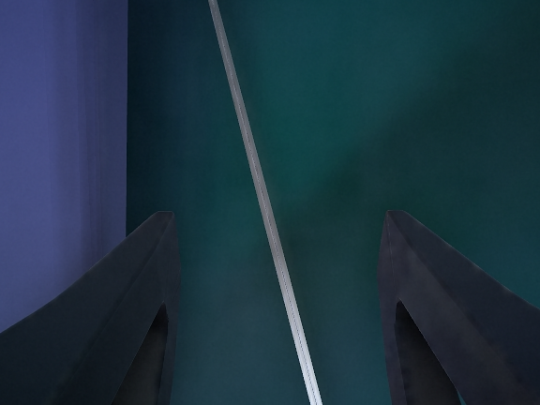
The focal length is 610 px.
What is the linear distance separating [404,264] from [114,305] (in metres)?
0.040

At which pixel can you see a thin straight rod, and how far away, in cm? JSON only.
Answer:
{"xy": [231, 66], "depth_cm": 9.6}

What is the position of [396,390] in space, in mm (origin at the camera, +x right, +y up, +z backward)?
(19, -28, -90)

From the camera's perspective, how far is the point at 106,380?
0.060 m

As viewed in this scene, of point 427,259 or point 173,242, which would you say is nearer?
point 427,259

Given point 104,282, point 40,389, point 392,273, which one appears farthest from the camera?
point 392,273

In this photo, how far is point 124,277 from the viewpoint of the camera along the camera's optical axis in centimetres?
6.9

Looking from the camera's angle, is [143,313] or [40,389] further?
[143,313]

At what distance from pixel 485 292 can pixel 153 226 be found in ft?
0.151

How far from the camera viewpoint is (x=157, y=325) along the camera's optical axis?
89mm

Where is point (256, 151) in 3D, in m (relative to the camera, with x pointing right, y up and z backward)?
(-0.002, 0.009, -0.103)

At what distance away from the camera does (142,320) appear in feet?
0.243

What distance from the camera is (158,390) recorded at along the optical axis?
0.085m

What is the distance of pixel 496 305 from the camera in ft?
0.205

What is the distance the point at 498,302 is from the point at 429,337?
0.012 metres

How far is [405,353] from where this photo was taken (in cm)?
8.7

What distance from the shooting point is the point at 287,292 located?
114 millimetres
